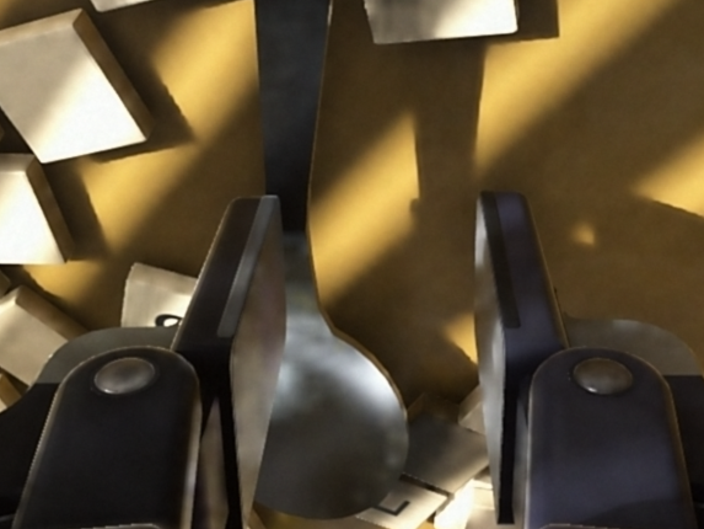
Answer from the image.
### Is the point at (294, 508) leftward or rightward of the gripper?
Left

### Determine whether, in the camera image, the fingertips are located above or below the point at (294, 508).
Above

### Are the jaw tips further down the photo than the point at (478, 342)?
No

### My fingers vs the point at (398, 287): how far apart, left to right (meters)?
Right by 0.002 metres

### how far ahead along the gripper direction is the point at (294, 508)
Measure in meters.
0.034 metres

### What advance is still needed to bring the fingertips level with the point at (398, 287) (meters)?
0.023 metres

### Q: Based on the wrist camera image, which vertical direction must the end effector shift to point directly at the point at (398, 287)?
Down

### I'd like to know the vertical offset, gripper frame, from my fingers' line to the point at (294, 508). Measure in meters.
Down by 0.072 metres

